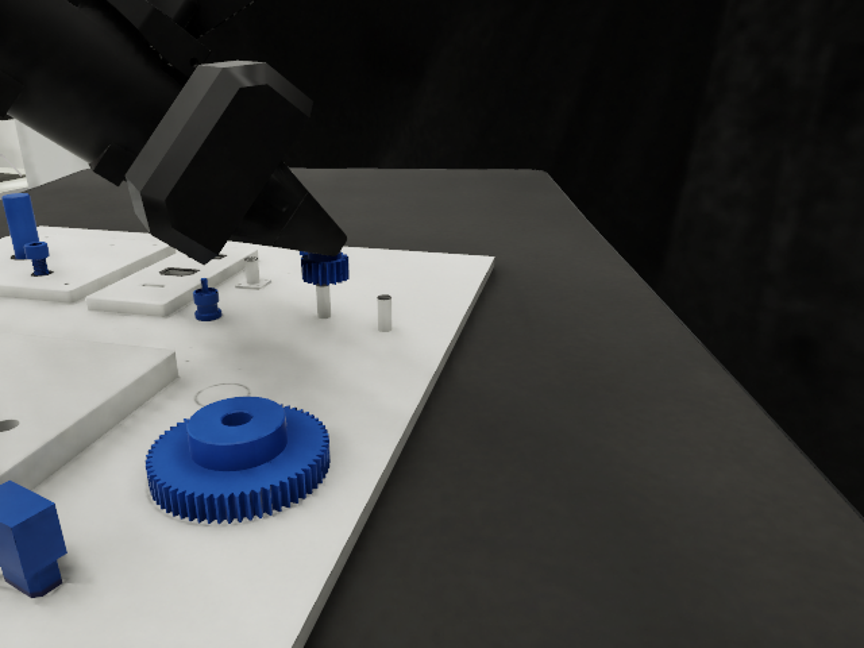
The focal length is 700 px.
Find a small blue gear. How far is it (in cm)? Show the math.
Pixel: (309, 262)
Opposite edges: (301, 270), (349, 266)
Span in the image = √((349 - 301)² + (270 - 266)²) = 48 px
Actual span ≈ 2.3 cm
Depth = focal length · actual span / span in the image = 700 · 2.3 / 48 = 33.5 cm
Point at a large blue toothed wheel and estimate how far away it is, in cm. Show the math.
Pixel: (239, 462)
Opposite edges: (146, 471), (329, 448)
Span in the image = √((329 - 146)² + (471 - 448)²) = 184 px
Actual span ≈ 6.1 cm
Depth = focal length · actual span / span in the image = 700 · 6.1 / 184 = 23.2 cm
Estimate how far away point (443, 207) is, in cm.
70.3
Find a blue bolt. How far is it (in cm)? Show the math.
Pixel: (37, 250)
Opposite edges: (37, 241), (37, 275)
Span in the image = 275 - 241 = 34 px
Actual span ≈ 2.1 cm
Depth = focal length · actual span / span in the image = 700 · 2.1 / 34 = 43.2 cm
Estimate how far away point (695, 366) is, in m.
0.353
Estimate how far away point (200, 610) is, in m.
0.188
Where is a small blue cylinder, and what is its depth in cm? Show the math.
Pixel: (205, 311)
Opposite edges: (205, 278), (209, 321)
Span in the image = √((209 - 205)² + (321 - 278)²) = 43 px
Actual span ≈ 2.4 cm
Depth = focal length · actual span / span in the image = 700 · 2.4 / 43 = 39.1 cm
